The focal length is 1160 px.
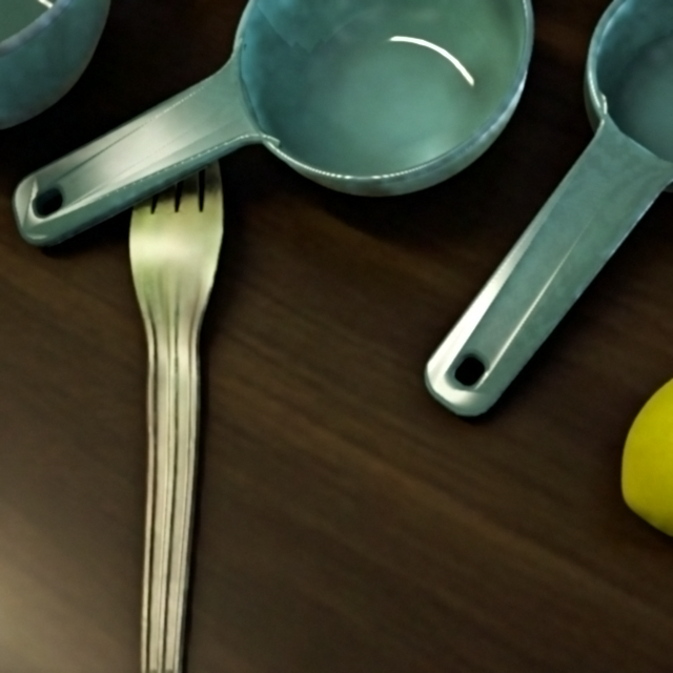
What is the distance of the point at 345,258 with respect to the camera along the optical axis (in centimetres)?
33.0

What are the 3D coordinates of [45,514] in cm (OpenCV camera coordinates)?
(-7.7, 4.7, 30.5)

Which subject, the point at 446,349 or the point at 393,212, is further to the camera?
the point at 393,212

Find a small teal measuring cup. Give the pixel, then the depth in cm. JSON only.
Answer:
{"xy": [518, 313], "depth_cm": 30.6}

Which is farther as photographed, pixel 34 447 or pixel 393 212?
pixel 393 212

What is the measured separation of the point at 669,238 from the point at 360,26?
0.363ft

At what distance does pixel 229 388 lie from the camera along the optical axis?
12.47 inches

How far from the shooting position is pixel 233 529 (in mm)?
302

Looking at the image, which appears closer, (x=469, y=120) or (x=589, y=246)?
(x=589, y=246)

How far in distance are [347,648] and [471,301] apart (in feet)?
0.330

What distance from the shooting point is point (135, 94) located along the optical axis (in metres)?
0.354

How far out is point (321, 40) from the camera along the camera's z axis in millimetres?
346

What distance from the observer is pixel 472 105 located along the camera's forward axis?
0.335 m

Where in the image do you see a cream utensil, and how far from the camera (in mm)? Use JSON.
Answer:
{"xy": [174, 329], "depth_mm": 317}

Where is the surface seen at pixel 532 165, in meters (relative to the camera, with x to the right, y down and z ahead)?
(0.057, -0.050, 0.340)

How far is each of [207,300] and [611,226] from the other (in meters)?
0.110

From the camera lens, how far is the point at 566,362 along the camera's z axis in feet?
1.037

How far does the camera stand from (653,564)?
29.4 centimetres

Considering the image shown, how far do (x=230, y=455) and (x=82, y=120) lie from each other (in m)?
0.117
